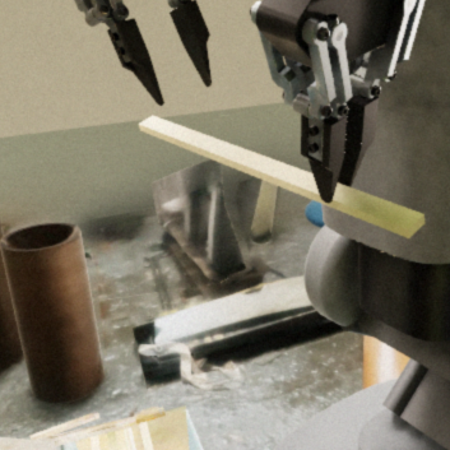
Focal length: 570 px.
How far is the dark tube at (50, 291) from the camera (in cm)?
140.4
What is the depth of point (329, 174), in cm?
30.8
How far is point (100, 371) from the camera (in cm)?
145.4
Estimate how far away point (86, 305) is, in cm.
138.1
